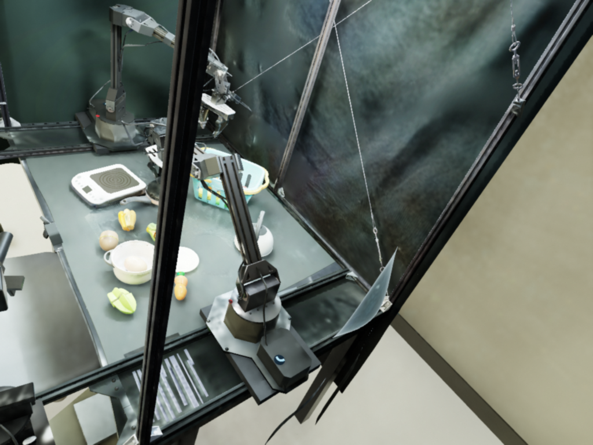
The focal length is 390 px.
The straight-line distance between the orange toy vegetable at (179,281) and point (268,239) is 307 mm.
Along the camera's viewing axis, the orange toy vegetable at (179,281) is 1024 mm out.
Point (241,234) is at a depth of 888 mm.
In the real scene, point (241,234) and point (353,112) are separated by 531 mm, point to point.
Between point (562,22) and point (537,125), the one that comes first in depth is point (562,22).
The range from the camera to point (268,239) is 1210 mm.
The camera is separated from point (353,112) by 1155 mm.
